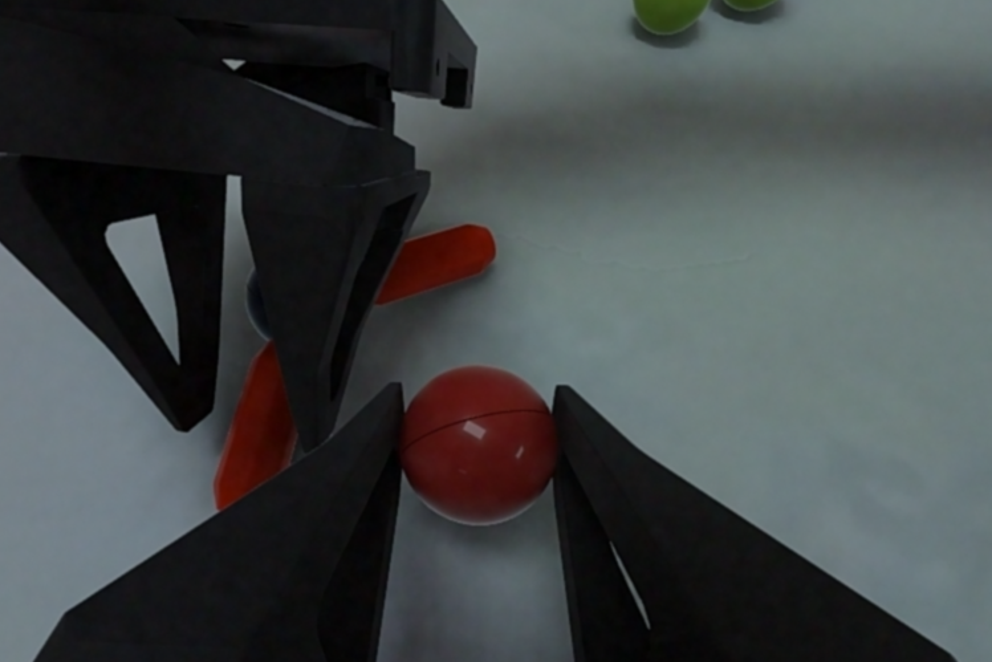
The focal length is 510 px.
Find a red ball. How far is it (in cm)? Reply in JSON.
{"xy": [483, 426], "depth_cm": 9.7}
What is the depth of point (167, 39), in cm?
7.9
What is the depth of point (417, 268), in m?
0.167
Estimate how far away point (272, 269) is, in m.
0.094
